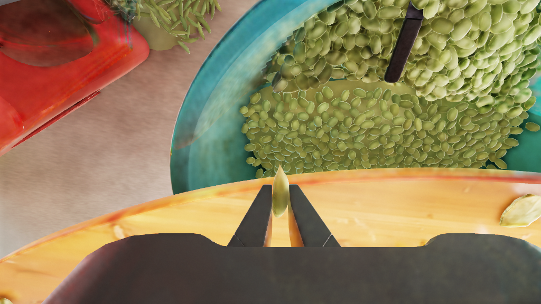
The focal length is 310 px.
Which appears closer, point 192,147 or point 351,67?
point 192,147

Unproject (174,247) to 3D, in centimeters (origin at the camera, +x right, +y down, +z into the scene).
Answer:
(-0.8, 0.8, 2.4)

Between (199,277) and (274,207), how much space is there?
0.378 feet

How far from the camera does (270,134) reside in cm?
37.3

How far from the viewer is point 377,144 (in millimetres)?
355

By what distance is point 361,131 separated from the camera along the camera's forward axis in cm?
34.4

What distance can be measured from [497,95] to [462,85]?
6.4 cm

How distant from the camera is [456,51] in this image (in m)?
0.256

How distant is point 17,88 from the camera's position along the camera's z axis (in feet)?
1.747

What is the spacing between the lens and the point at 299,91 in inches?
13.60

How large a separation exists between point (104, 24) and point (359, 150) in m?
0.720

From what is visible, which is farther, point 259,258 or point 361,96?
point 361,96

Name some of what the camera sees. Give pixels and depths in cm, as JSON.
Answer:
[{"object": "loose pod", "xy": [279, 202], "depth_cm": 13.2}, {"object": "red stool", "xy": [28, 91], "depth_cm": 54.7}, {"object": "small dark flat bar", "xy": [401, 48], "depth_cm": 25.5}]

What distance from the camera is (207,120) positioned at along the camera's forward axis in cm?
25.7

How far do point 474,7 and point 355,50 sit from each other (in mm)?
94

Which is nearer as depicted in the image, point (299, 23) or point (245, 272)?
point (245, 272)

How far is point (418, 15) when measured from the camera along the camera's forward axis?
23.6cm

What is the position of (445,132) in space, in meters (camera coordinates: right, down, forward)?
(0.201, -0.022, 0.351)
